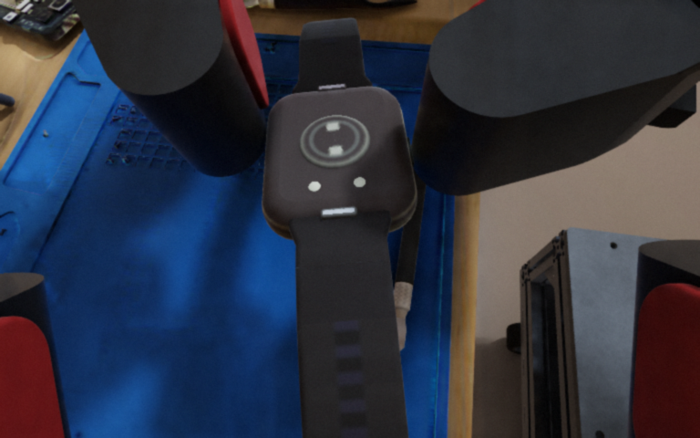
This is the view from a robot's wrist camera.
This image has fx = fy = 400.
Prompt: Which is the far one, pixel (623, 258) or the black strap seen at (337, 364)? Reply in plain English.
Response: From the camera's viewpoint, the farther of pixel (623, 258) and the black strap seen at (337, 364) is pixel (623, 258).

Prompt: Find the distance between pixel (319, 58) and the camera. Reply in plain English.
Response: Pixel (319, 58) sits 12.5 cm from the camera.

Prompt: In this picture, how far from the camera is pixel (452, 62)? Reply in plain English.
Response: The camera is separated from pixel (452, 62) by 7.7 cm.

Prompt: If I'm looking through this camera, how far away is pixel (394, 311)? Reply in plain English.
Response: Relative to the camera, pixel (394, 311) sits at a depth of 8.2 cm.

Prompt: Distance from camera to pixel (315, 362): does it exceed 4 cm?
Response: yes

